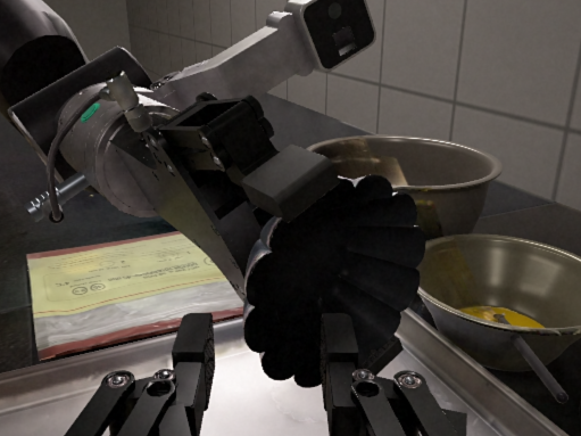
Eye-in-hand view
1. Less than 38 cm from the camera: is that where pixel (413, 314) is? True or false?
false
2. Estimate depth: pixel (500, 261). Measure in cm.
54.6 cm
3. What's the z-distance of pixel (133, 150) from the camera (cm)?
23.5 cm
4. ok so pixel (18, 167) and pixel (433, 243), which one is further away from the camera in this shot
pixel (18, 167)
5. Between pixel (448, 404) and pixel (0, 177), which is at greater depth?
pixel (0, 177)
